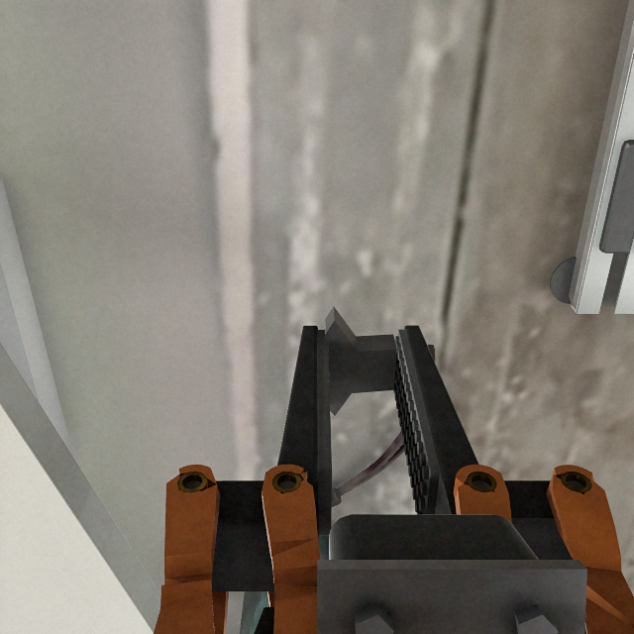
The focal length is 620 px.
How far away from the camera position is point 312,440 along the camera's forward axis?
0.473 ft

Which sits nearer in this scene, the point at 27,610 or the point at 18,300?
the point at 18,300

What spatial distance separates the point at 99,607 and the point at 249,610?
7.6cm

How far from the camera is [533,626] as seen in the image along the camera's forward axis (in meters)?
0.061

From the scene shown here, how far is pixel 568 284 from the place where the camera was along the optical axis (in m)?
0.241

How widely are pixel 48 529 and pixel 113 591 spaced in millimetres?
41

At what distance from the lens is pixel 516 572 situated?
6.2 centimetres

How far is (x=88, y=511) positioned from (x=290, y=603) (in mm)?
172

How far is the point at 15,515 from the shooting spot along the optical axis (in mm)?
237

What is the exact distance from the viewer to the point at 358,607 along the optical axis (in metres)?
0.063

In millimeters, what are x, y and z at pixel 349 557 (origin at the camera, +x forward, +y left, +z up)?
(69, -4, -26)

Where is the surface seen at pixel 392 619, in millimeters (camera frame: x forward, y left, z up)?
(63, -8, -30)

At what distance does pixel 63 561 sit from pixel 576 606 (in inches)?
9.29

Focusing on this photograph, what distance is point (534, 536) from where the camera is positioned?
126mm

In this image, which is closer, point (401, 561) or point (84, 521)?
point (401, 561)

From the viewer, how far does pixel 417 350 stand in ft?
0.585

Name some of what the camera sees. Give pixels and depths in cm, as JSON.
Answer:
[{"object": "dark knife end cap", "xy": [350, 376], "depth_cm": 19.2}]

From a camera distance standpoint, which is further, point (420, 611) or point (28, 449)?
point (28, 449)
